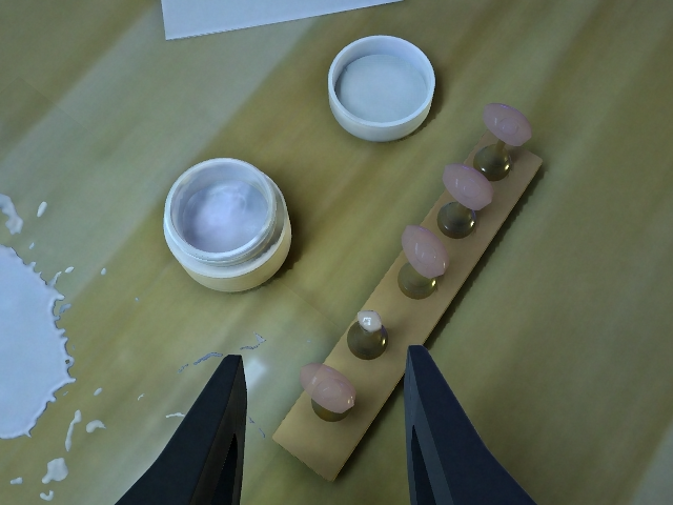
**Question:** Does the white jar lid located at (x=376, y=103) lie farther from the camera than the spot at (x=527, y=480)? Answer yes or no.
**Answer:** Yes.

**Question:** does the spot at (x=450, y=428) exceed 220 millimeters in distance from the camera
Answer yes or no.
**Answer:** No.

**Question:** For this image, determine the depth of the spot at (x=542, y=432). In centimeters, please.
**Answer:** 17.8 centimeters.

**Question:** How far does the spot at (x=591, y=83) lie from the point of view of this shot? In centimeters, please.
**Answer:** 21.3 centimeters.

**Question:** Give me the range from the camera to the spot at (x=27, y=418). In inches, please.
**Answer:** 7.1 inches.

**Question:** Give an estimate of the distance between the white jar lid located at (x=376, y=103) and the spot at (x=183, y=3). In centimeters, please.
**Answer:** 7.7 centimeters.

